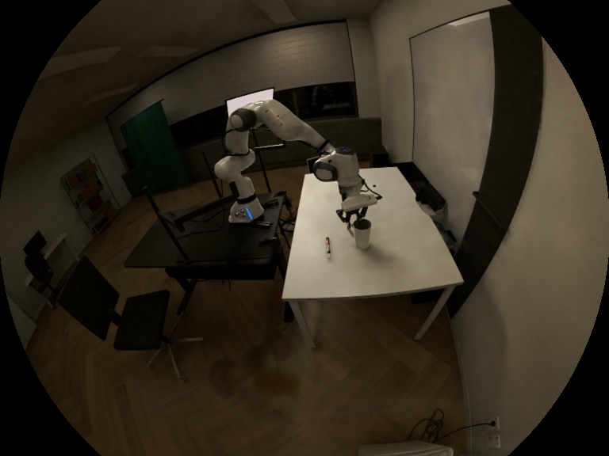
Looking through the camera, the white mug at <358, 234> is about 926 mm away.
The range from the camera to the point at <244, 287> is 1820 mm.
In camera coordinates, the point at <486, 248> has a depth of 834 mm.
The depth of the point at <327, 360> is 1211 mm.
